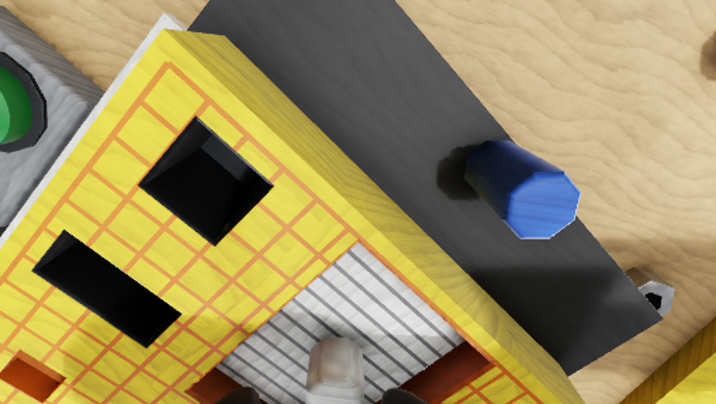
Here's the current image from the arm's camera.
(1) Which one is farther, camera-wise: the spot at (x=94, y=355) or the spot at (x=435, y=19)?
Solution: the spot at (x=435, y=19)
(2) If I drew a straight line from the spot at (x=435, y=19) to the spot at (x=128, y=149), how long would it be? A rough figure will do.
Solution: 11 centimetres
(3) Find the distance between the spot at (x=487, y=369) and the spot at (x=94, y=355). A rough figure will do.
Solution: 10 centimetres
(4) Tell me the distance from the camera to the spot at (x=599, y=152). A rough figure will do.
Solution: 16 centimetres
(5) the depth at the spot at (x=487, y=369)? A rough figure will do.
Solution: 10 centimetres
